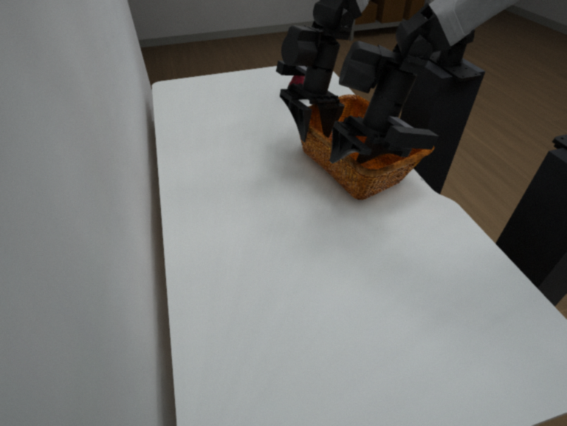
How far is point (88, 303) from where the picture was taken (mm)? Tell me briefly.
349 mm, roughly.

Estimate depth: point (261, 302). (Unit: mm) Tell me briefly.
614 mm or so.

Work out how far point (153, 95) is from the camera's viewpoint. (Unit: mm) Tell me briefly.
Depth: 1161 mm.

Is point (193, 390) in excess of 700 mm from the lens? (yes/no)
No.

Is point (51, 119) at less than 200 mm from the camera? (yes/no)
No.

Point (460, 312) — depth (mm)? Tell me briefly.
Around 596 mm.

